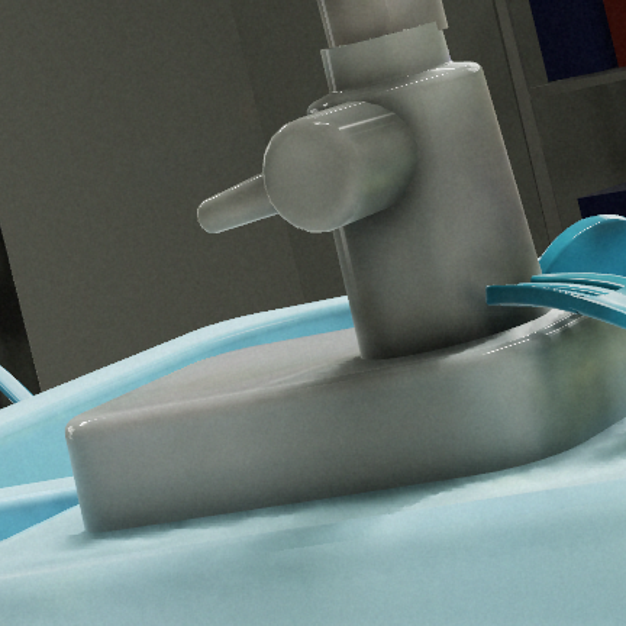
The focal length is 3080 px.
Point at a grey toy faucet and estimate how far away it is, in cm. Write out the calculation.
Pixel: (364, 145)
Edge pixels: (321, 98), (382, 489)
Size in pixels = √((382 - 321)² + (489 - 98)²) = 396 px
Physical size ≈ 5.5 cm
Distance = focal length × physical size / size in pixels = 3080 × 5.5 / 396 = 42.8 cm
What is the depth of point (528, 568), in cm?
39.6
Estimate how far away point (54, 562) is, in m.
0.442
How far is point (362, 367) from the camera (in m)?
0.436
